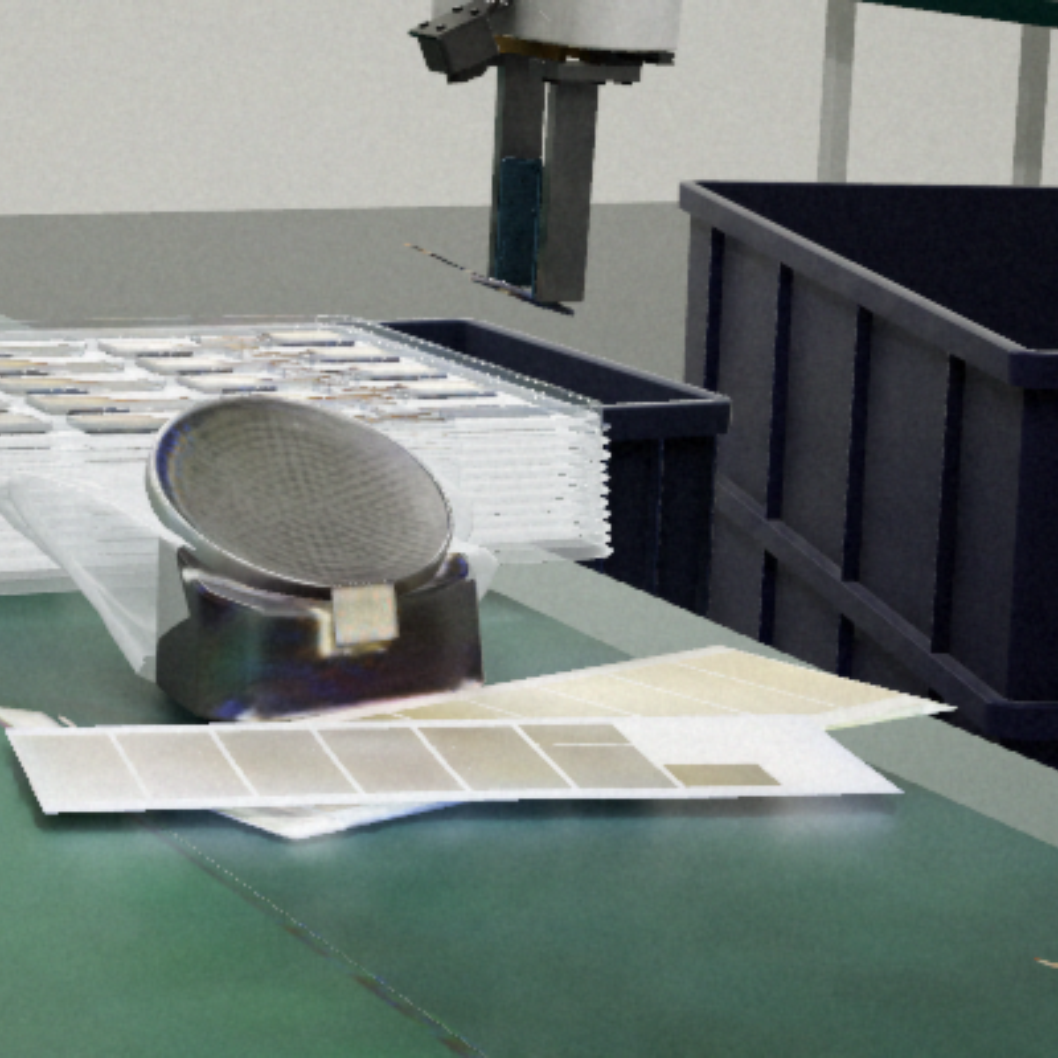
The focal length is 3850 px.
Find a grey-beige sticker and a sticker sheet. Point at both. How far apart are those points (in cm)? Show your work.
Grey-beige sticker: at (739, 776), depth ~ 127.2 cm
Sticker sheet: at (310, 763), depth ~ 127.2 cm
Offset across the image ~ 14.2 cm
Depth offset = 127.2 - 127.2 = 0.0 cm
Straight-line distance = sqrt(offset across the image**2 + depth offset**2) = sqrt(14.2**2 + 0.0**2) = 14.2 cm
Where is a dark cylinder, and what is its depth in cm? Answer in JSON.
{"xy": [265, 511], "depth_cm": 137.9}
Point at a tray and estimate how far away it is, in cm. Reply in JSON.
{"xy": [56, 384], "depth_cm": 167.6}
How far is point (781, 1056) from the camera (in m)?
1.017
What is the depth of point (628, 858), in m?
1.196
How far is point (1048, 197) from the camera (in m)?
3.483
